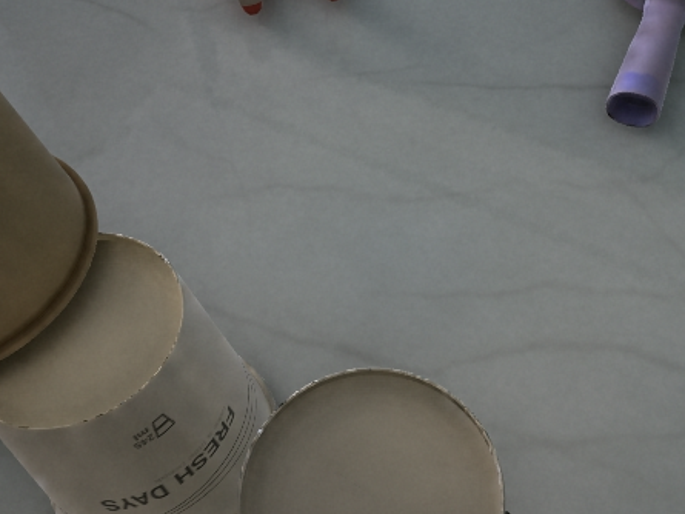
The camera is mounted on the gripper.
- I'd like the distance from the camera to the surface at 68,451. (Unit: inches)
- From where the picture was taken, the surface at 68,451 is about 6.5 in away.
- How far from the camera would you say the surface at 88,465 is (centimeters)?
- The depth of the surface at 88,465 is 17.2 cm.
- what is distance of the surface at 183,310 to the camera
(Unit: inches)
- The depth of the surface at 183,310 is 6.8 in.
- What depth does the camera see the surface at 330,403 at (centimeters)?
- In camera coordinates, the surface at 330,403 has a depth of 15.5 cm.
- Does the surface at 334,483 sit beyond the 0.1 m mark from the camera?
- Yep.
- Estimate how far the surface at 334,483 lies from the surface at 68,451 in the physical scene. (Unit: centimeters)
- Between the surface at 68,451 and the surface at 334,483, the distance is 6.3 cm.
